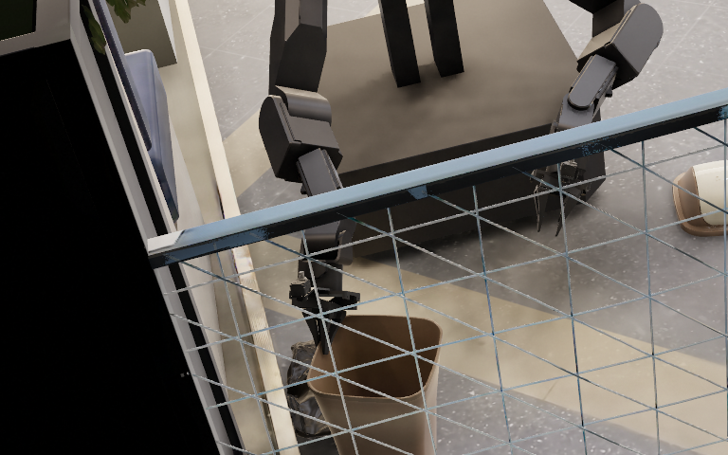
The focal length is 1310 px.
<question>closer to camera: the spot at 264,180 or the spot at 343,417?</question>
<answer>spot at 343,417</answer>
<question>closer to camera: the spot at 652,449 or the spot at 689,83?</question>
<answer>spot at 652,449</answer>
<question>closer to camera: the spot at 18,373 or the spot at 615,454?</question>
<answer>spot at 18,373</answer>
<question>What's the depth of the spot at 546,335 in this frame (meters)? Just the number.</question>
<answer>2.44</answer>
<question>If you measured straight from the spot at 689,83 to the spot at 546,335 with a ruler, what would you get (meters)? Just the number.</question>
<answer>0.88</answer>
